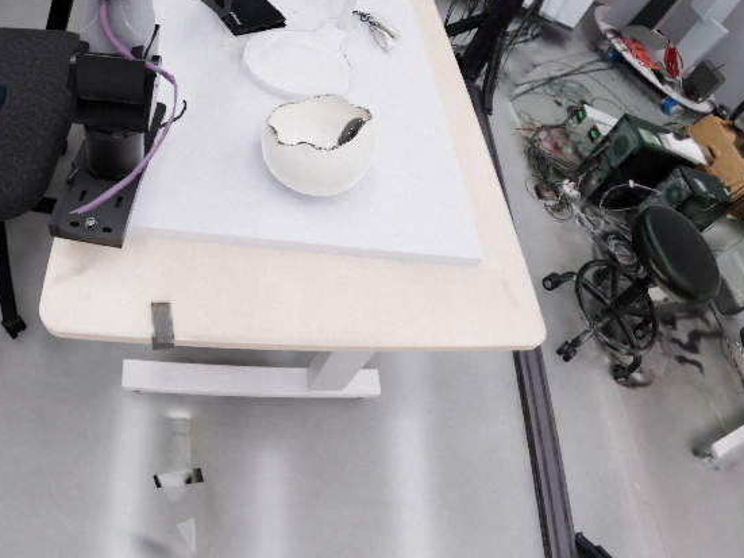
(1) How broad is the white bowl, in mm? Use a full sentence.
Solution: The white bowl measures 129 mm across.
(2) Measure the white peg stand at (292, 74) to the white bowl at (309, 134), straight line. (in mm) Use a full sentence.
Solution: Going straight from the white peg stand at (292, 74) to the white bowl at (309, 134) covers 127 mm.
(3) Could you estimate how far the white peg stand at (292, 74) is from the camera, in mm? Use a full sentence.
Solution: Measured from the camera, the white peg stand at (292, 74) is 699 mm away.
